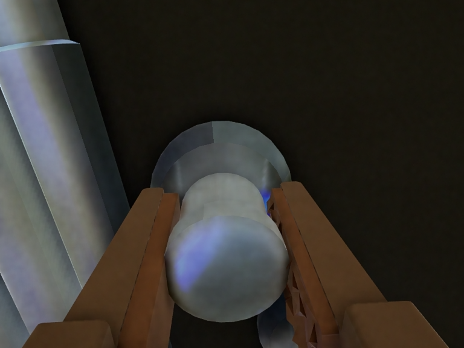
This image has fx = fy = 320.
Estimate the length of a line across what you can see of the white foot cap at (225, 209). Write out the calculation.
True size ≈ 4.0 cm
Opposite edges: (210, 121), (244, 319)
Size in pixels = √((244 − 210)² + (319 − 121)²) = 201 px
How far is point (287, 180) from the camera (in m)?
0.073
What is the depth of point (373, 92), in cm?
8.2
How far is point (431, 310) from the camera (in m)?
0.109
